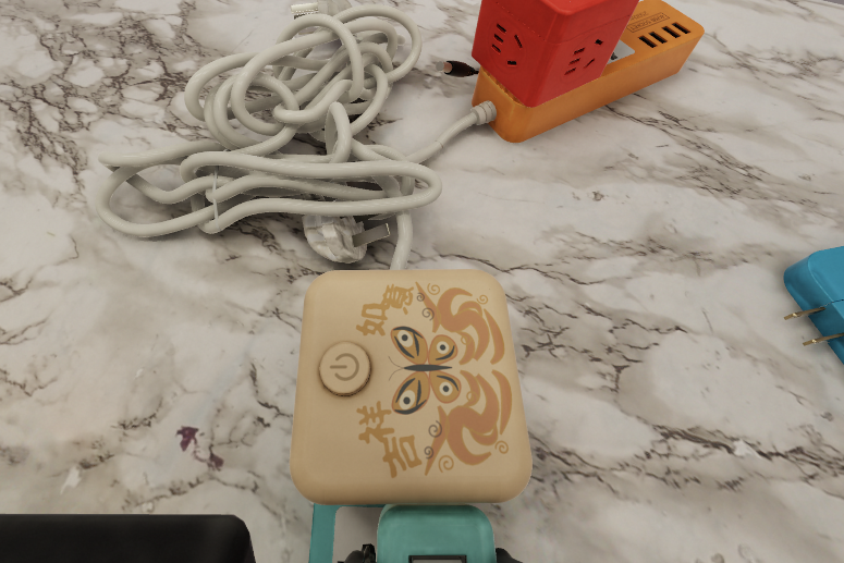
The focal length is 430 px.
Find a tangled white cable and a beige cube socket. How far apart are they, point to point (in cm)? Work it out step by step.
Tangled white cable: pixel (327, 228), depth ≈ 20.7 cm
Beige cube socket: pixel (420, 342), depth ≈ 11.0 cm
Gap in the image plane ≈ 4.7 cm
Depth gap = 20.7 - 11.0 = 9.7 cm
Straight-line distance = √(gap in the image plane² + depth gap²) = √(4.7² + 9.7²) = 10.8 cm
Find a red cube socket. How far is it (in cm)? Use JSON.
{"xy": [540, 40], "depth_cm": 21.5}
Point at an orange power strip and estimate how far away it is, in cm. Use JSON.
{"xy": [649, 26], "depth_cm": 28.9}
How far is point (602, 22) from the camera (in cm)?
21.6
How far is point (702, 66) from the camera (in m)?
0.315
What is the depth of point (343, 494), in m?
0.094
